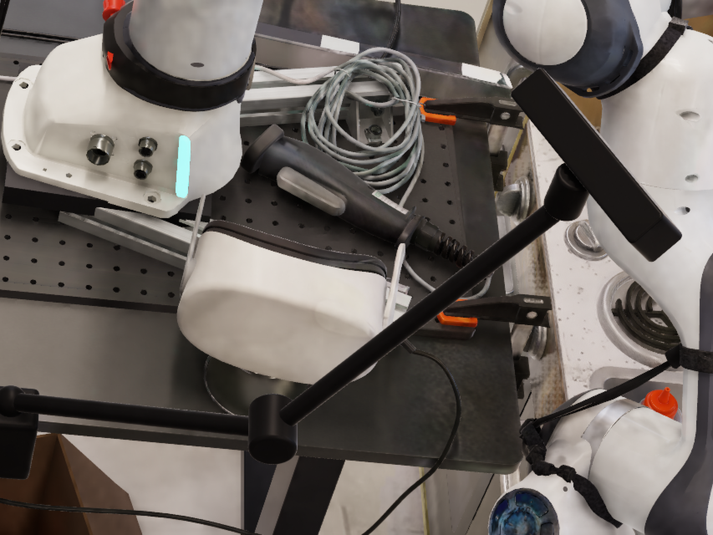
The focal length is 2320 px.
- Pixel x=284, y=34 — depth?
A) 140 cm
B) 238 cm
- B)
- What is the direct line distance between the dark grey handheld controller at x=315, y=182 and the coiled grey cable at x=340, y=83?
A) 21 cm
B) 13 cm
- B)
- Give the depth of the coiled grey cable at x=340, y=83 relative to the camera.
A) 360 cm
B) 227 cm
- B)
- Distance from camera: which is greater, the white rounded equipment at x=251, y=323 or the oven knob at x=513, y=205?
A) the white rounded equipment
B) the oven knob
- B)
